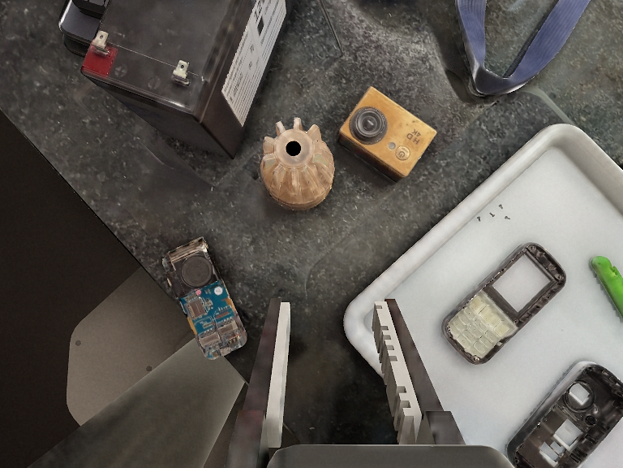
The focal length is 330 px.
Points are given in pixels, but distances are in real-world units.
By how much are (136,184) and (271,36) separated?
0.155 meters

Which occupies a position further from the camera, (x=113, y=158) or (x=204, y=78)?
(x=113, y=158)

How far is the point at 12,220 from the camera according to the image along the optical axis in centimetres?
115.6

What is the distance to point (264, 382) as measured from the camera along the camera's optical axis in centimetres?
8.6

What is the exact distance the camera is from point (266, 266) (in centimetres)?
26.8

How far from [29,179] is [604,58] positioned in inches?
59.43

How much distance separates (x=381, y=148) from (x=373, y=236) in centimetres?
6.9

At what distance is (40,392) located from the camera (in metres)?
1.133

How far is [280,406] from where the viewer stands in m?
0.081

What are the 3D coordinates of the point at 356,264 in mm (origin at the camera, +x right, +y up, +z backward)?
(36, -24, -268)

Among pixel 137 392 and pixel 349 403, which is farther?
pixel 137 392

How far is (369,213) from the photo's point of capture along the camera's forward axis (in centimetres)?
27.0

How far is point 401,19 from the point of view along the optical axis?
0.276m

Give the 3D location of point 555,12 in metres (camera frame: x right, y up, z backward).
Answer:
(0.193, 0.175, -0.265)

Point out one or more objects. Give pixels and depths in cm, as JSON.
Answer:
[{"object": "blue phone circuit board", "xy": [225, 327], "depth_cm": 25.9}, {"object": "light brown holder", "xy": [288, 175], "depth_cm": 20.4}]

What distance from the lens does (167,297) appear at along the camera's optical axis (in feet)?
2.545

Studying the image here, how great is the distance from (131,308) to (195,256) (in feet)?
2.072

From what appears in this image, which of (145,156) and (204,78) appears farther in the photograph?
(145,156)
